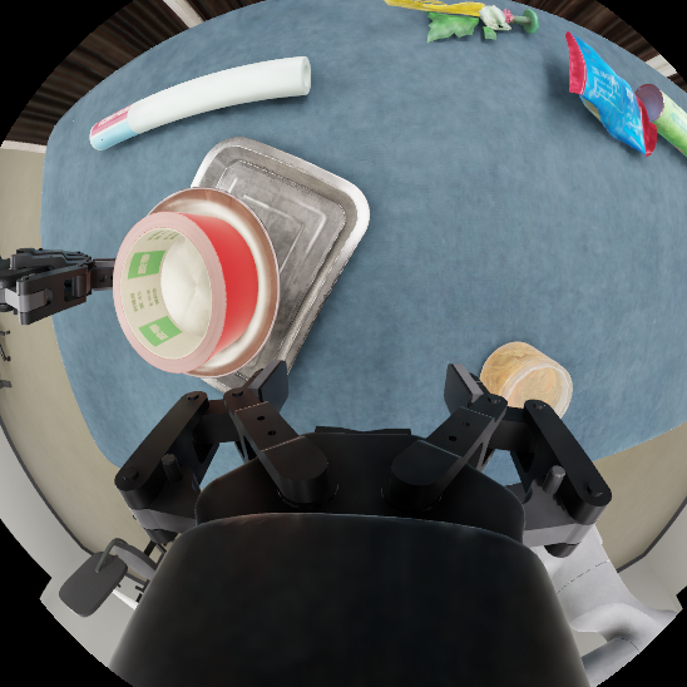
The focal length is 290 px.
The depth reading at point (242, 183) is 24.8 centimeters.
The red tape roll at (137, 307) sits 16.7 centimeters from the camera.
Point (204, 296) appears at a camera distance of 19.3 centimeters.
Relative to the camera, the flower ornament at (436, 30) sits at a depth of 16.4 centimeters.
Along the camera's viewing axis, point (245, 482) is 6.4 centimeters out.
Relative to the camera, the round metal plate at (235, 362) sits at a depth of 20.1 centimeters.
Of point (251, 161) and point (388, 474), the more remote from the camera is point (251, 161).
